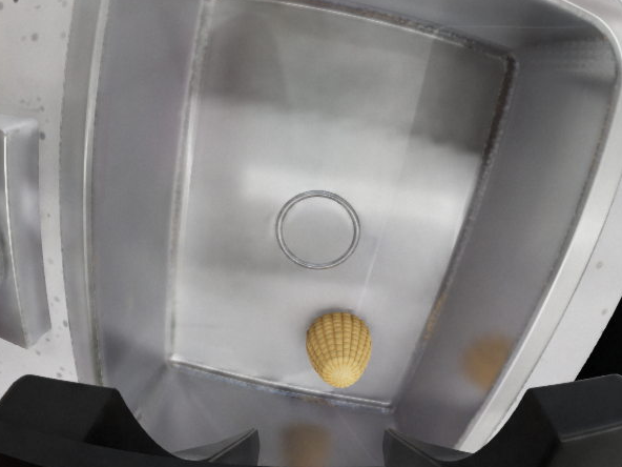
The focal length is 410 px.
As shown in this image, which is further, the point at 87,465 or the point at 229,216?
the point at 229,216

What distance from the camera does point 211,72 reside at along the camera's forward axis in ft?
0.55

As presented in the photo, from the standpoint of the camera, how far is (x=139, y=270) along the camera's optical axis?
169mm

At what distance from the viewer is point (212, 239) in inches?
7.80

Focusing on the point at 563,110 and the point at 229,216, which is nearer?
the point at 563,110

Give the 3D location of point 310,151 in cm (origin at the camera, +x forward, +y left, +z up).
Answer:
(17.9, 0.0, 3.6)

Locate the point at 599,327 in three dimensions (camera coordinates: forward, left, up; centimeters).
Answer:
(13.0, -11.3, -3.6)

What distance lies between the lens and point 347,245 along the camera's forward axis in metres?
0.20

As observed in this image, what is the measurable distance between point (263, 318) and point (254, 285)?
0.065 ft

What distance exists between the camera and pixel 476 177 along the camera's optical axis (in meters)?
0.18

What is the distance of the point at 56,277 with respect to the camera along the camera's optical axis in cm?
13.6

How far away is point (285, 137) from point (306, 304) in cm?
8.5

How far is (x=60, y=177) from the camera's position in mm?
118

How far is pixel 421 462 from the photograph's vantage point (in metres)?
0.10

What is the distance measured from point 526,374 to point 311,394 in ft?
0.43

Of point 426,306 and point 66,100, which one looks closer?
point 66,100

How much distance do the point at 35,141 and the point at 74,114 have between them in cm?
2.0
